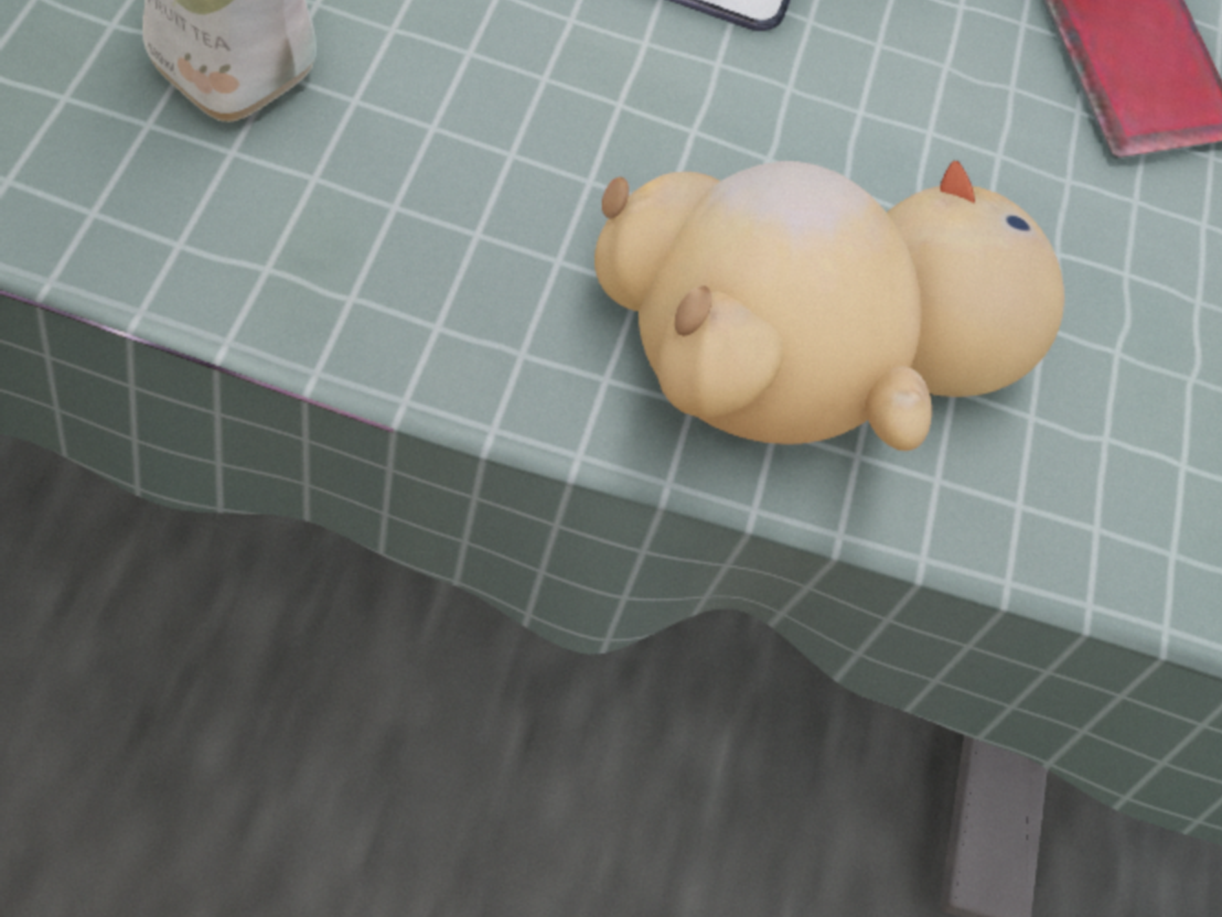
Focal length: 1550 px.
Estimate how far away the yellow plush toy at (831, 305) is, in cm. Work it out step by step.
Real size ≈ 18.2 cm
Edge pixels: (624, 305), (1062, 305)
Apparent size = 1062 - 624 = 438 px
Depth = focal length * real size / apparent size = 1550 * 18.2 / 438 = 64.4 cm
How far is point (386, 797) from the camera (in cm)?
124.1
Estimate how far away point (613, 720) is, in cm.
130.9
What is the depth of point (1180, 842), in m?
1.349
